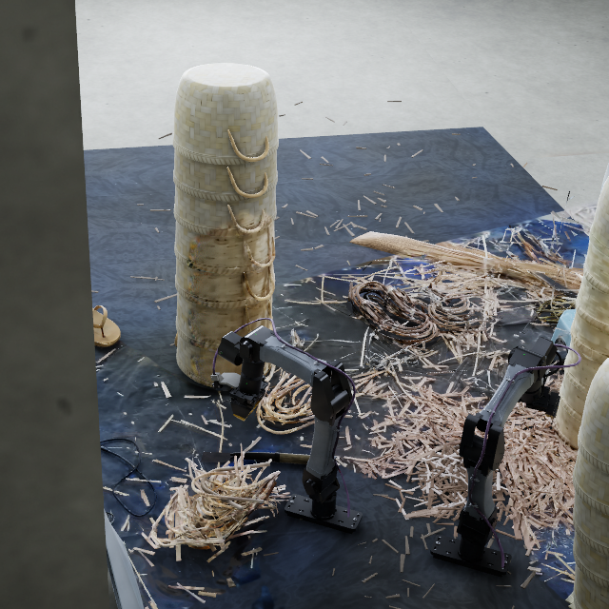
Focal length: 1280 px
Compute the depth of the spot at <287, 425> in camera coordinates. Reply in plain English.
Depth: 3.70 meters.
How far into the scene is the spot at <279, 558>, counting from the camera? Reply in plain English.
It's 3.26 meters away.
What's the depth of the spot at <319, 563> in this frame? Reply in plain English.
Close to 3.24 meters.
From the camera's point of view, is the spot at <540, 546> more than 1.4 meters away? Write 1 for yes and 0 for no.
1
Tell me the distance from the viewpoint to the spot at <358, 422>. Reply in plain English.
I'd say 3.73 meters.
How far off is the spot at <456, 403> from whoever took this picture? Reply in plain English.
3.80 meters.
